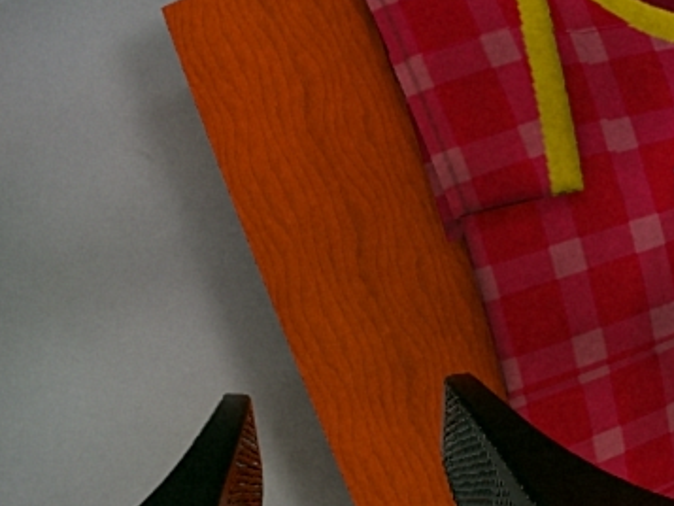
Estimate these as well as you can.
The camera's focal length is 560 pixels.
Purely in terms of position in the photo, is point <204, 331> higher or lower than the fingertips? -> Point <204, 331> is higher in the photo.
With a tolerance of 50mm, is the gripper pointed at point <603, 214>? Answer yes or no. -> No
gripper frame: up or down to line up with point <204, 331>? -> It's down.
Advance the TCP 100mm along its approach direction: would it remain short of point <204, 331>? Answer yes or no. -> Yes
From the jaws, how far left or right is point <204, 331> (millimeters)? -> That's 68mm to the left.
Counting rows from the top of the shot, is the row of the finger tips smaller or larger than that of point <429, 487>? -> The row number is smaller for the finger tips.
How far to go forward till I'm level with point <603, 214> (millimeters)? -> 108mm ahead.
